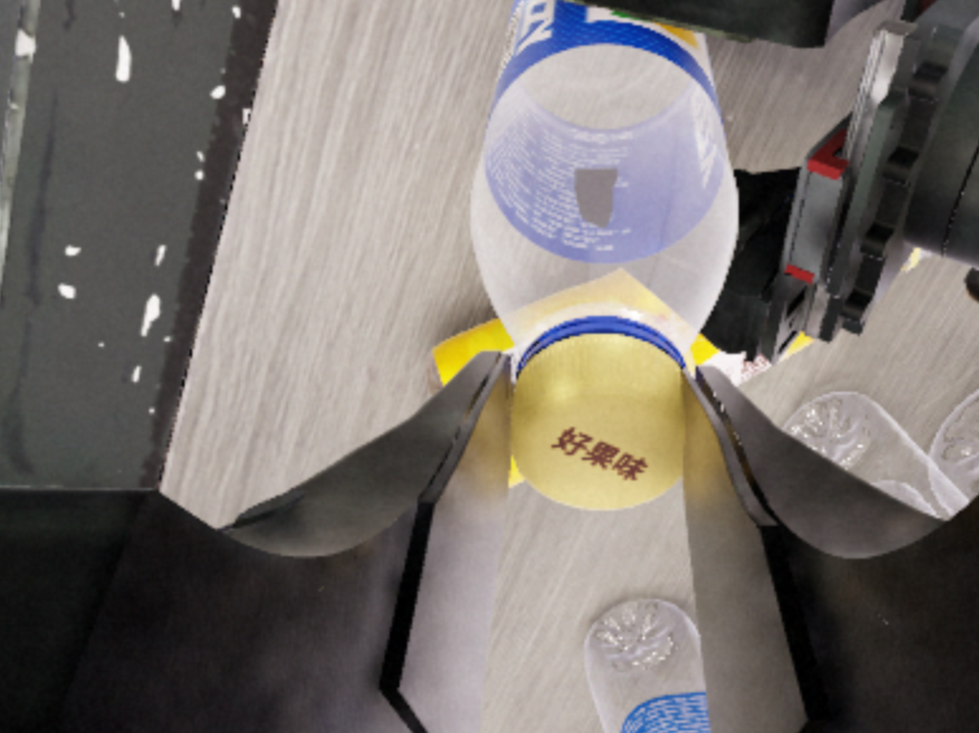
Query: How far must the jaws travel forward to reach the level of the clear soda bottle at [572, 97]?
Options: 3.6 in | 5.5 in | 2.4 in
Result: 2.4 in
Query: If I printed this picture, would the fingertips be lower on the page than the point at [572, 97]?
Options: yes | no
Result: yes
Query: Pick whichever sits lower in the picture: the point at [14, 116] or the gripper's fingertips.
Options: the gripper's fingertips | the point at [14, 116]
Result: the gripper's fingertips
